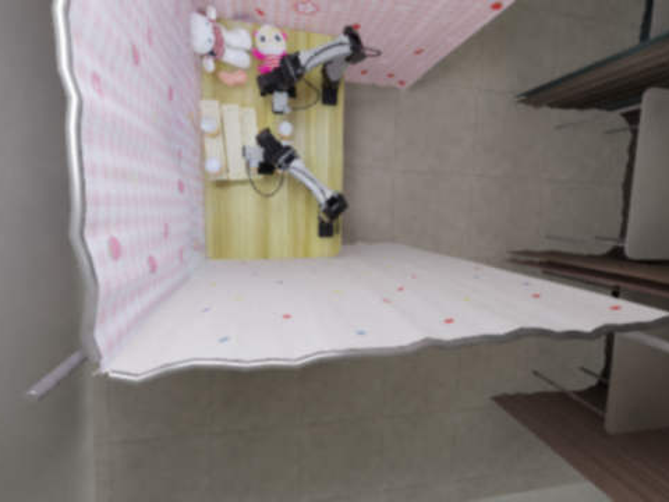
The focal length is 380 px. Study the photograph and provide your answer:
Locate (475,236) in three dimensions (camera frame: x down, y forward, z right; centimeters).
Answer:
(-10.7, 276.8, 106.5)

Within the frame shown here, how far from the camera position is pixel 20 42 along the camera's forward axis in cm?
167.5

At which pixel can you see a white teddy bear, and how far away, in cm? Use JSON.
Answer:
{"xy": [202, 34], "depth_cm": 144.8}

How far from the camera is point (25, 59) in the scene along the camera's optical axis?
5.627ft

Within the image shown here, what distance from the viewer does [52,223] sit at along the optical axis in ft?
6.367

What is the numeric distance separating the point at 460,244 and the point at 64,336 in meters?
2.506

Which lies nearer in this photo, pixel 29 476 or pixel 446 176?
pixel 29 476

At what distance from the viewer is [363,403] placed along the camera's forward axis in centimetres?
275.3

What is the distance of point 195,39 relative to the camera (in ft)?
4.759

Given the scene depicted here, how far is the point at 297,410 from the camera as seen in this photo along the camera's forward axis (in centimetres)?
266.6

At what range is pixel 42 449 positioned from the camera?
1874mm

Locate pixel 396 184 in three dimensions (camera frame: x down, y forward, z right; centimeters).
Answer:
(-45.7, 261.0, 44.4)

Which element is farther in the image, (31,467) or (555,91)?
(555,91)

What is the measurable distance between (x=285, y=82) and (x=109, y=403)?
2.250m

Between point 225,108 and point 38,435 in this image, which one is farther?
point 38,435

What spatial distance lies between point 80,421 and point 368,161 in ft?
7.709

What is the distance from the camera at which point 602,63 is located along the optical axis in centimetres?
196.6

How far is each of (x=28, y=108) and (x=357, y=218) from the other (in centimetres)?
178.1
